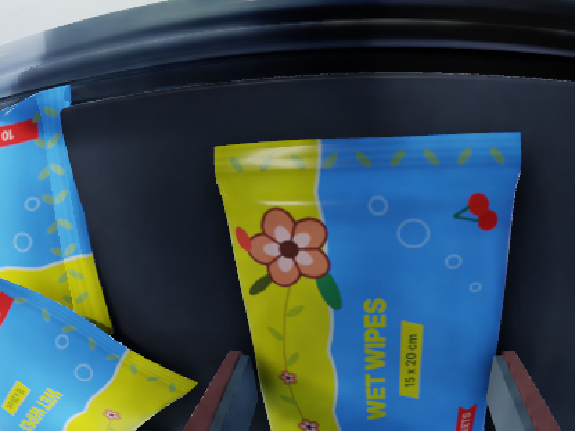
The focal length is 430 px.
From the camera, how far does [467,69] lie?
116 millimetres

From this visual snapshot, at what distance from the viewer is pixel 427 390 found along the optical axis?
129 mm

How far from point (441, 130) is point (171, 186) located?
8.6 cm

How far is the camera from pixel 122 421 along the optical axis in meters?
0.15

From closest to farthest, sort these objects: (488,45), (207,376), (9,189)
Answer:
(488,45), (9,189), (207,376)

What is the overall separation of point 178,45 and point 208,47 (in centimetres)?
1.2

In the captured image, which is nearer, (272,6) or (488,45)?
(488,45)

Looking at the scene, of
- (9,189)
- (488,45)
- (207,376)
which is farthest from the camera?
(207,376)

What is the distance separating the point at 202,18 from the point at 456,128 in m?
0.10

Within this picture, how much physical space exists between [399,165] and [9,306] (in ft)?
0.45

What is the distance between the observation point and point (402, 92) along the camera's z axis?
0.12 metres

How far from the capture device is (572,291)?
0.12 m

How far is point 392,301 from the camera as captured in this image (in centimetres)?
12.1

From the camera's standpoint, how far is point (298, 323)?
0.421ft

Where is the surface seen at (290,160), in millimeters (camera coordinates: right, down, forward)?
(1, -16, 125)

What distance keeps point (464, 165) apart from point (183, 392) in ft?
0.42

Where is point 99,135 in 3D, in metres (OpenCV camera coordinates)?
(-0.065, -0.027, 0.137)

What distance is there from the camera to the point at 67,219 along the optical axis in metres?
0.14

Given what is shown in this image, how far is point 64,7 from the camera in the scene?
112.4cm

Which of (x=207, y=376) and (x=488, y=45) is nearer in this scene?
(x=488, y=45)

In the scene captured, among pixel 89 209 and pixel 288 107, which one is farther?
pixel 89 209

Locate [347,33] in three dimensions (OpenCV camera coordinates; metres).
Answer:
(0.016, -0.054, 0.120)
